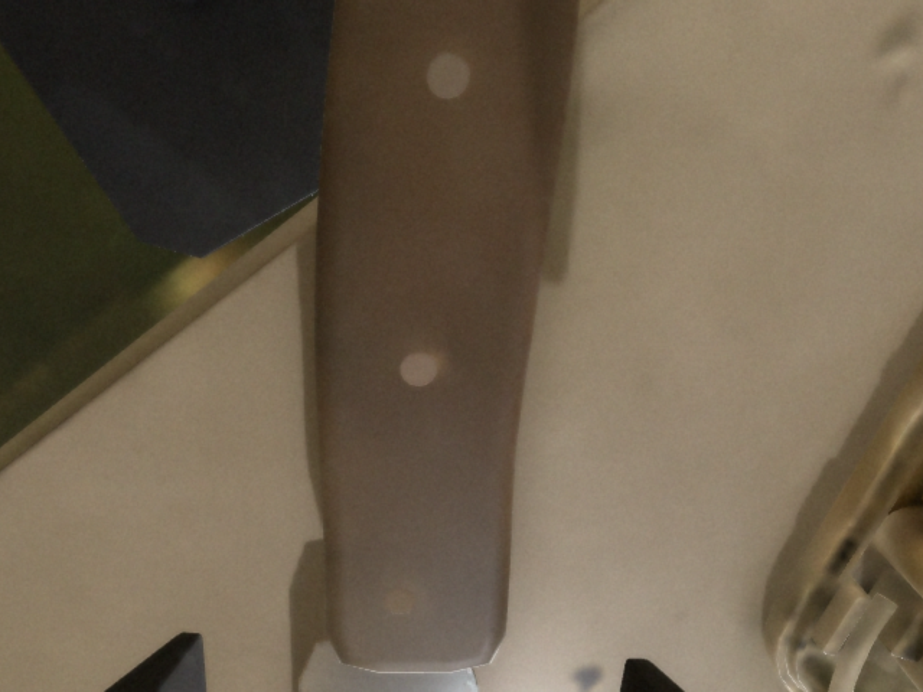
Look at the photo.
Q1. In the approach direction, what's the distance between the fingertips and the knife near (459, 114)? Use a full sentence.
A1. Measured along the approach axis, the fingertips are short of the knife near (459, 114) by 1.4 centimetres.

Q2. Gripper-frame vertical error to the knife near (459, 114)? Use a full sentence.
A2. For the arm to point straight at the knife near (459, 114), its up/down shift in the gripper's own frame is 7.6 centimetres up.

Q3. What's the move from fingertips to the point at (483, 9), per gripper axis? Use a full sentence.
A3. In the end effector's own frame, reaching the point at (483, 9) takes a move of 0.8 centimetres to the right, 8.7 centimetres up and 1.4 centimetres forward.

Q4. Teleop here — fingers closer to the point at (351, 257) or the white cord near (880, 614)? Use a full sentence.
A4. Given the point at (351, 257) and the white cord near (880, 614), the closer one to the gripper is the point at (351, 257).

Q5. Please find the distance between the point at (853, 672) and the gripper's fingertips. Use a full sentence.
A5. Measured at the fingertips, my distance to the point at (853, 672) is 7.8 centimetres.

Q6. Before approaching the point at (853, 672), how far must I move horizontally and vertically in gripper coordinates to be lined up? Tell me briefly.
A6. Go 7.4 centimetres to the right and 1.5 centimetres down.

